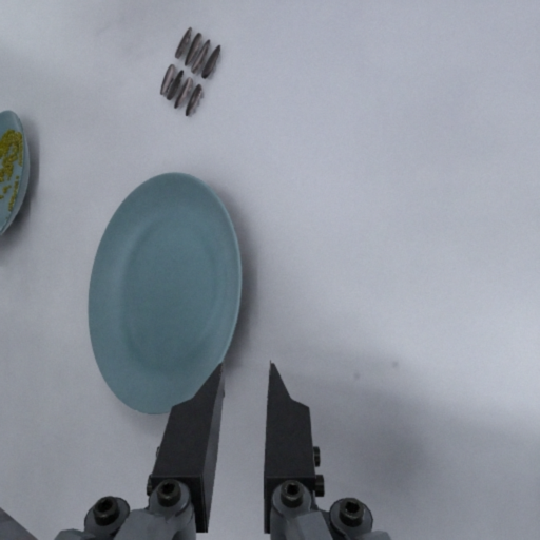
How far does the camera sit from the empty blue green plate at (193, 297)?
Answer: approx. 33.5 centimeters
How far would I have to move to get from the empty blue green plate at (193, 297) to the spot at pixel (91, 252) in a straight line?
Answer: approx. 17.0 centimeters
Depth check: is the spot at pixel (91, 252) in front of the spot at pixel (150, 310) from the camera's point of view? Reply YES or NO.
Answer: NO
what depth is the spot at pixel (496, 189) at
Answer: approx. 21.6 centimeters
